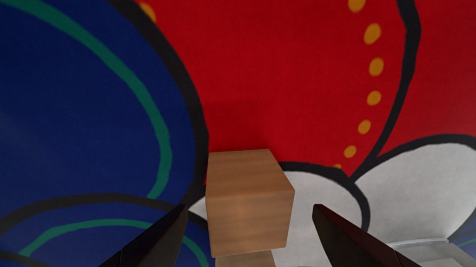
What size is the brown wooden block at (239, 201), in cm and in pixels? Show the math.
Actual size ~ 4.9 cm
Endpoints: (206, 205), (294, 195)
Size in the image = sqrt((294 - 206)**2 + (205 - 195)**2) = 89 px
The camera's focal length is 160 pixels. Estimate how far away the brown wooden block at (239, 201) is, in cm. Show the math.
Depth = focal length * actual size / size in the image = 160 * 4.9 / 89 = 8.8 cm
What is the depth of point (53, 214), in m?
0.134
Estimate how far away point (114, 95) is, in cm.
10.5
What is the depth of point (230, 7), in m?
0.094
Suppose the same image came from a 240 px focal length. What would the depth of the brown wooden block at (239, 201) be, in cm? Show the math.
Depth = focal length * actual size / size in the image = 240 * 4.9 / 89 = 13.2 cm
